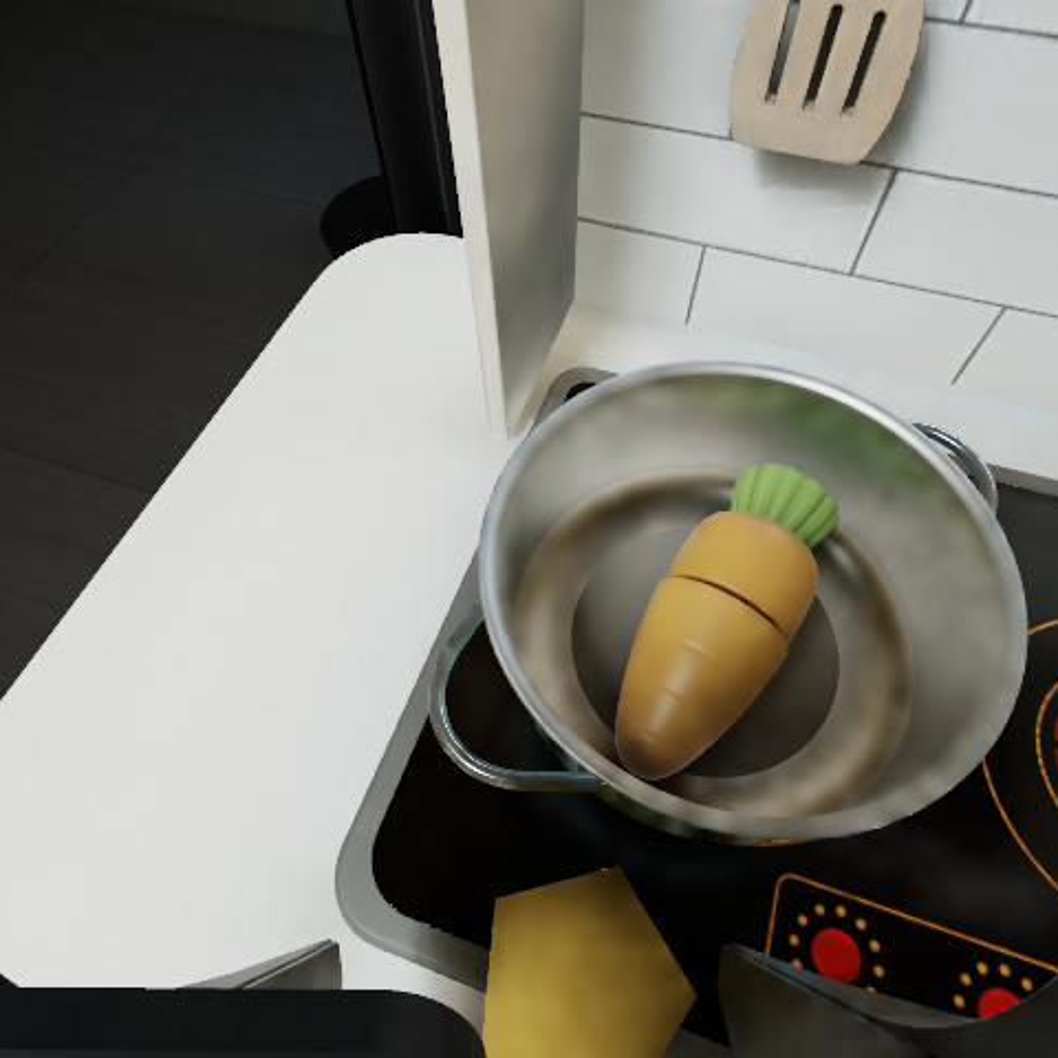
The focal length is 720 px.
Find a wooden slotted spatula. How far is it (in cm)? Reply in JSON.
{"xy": [843, 137], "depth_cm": 18.5}
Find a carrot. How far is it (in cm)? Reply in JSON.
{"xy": [693, 671], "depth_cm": 16.9}
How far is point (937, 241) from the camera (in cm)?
22.2
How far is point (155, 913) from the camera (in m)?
0.177
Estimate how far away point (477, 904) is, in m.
0.174
